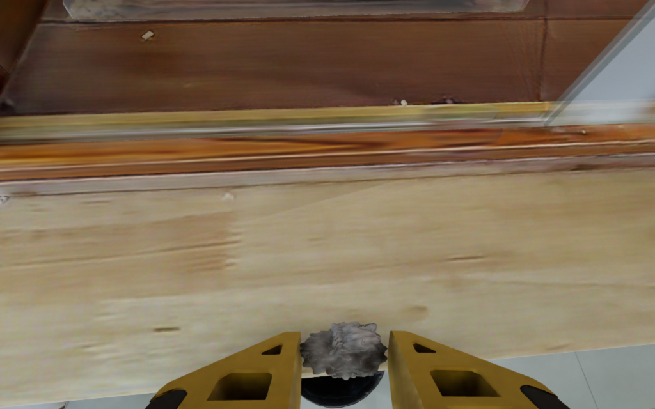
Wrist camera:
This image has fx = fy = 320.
Query: Determine if the end effector, advanced 10 cm along its pointing direction, would still be short of the glass sliding door seen at (591, 66).
Result: nope
Query: pointing at the glass sliding door seen at (591, 66): required horizontal and vertical move
No need to be exact.
Result: right: 10 cm / up: 7 cm
